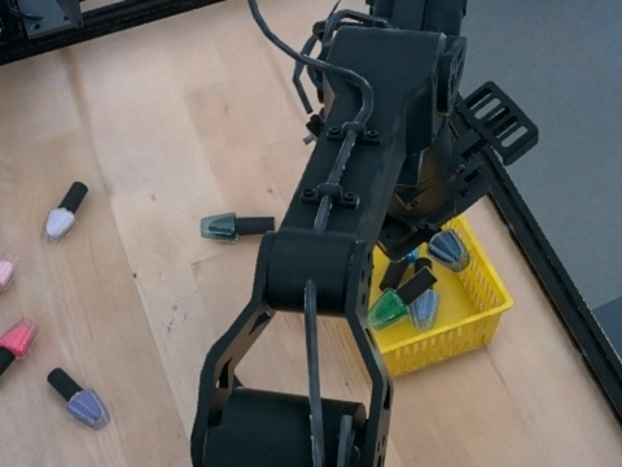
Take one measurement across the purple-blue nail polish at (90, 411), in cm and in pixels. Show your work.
Physical size ≈ 3.4 cm
Opposite edges: (73, 395), (105, 426)
Size in pixels = √((105 - 73)² + (426 - 395)²) = 45 px
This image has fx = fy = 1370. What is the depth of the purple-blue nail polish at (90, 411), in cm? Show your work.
Distance from the camera = focal length · physical size / size in pixels = 1370 · 3.4 / 45 = 103.5 cm
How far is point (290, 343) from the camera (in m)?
1.072
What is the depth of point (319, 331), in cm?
107.7
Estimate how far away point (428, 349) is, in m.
1.018
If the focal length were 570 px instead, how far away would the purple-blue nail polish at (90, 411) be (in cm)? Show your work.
Distance from the camera = focal length · physical size / size in pixels = 570 · 3.4 / 45 = 43.1 cm
